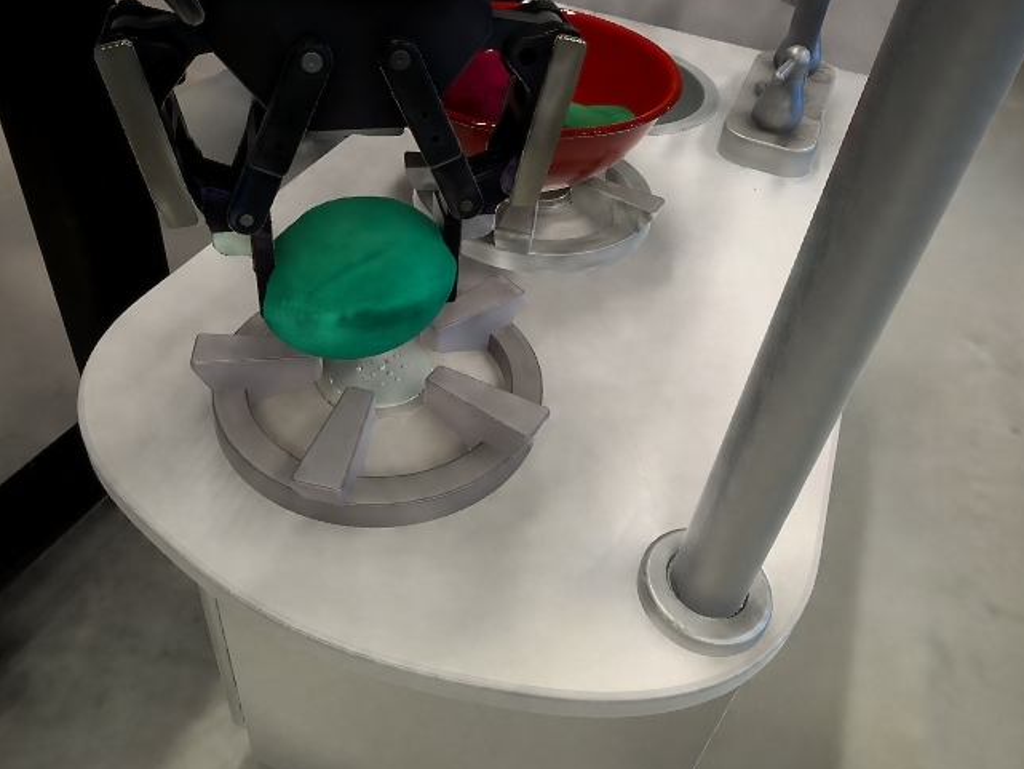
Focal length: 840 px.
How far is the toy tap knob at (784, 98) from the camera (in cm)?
47.6
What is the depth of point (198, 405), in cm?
33.3
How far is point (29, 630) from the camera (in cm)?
70.6
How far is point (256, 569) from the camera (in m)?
0.279
